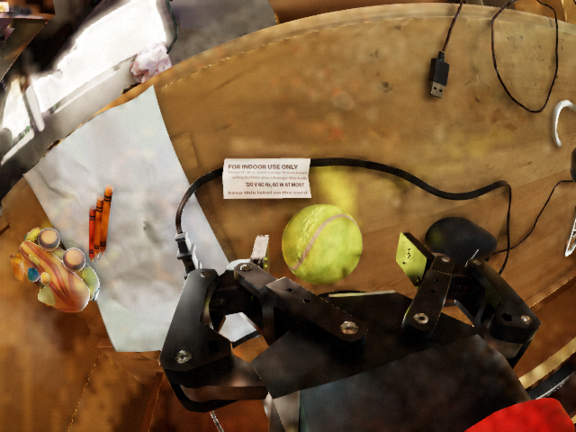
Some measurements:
The distance from the camera to the green tennis ball at (334,235) is 16.8 cm.
Measured from the camera, the orange toy car at (76,282) is 21.9 cm away.
The straight-line distance between the power cord at (234,177) and the white coat hanger at (554,119) is 34.4 cm.
Between the power cord at (234,177) and the point at (209,251), the one that comes first in depth is the power cord at (234,177).
The white coat hanger at (554,119) appears at a camera distance of 15.9 cm.
